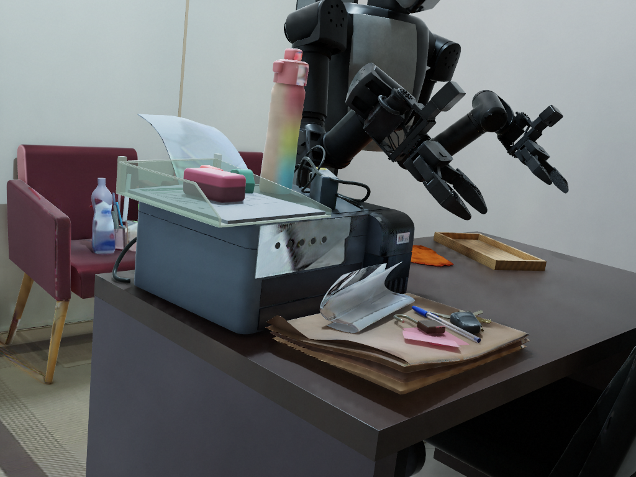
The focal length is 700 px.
distance from camera to the clear tray at x=159, y=186? Answer in a sentence. That's 1.06 m.
what is distance of the spot at pixel x=329, y=51 to the camera
Tell me briefly. Looks like 1.59 m.
Give me the depth of the pink note slips at x=418, y=336. Tell me briefly. About 1.04 m from the camera.
In the actual world, the spot at pixel x=367, y=115 is how far from the pink note slips at x=418, y=336? Tell me briefly. ~0.47 m
At what distance from the camera does the orange cloth at x=422, y=254 appear? Tell me briefly. Roughly 1.75 m from the viewpoint.
distance from the orange cloth at x=422, y=254 to the clear tray at x=159, y=186? Tell me briefly. approx 0.86 m
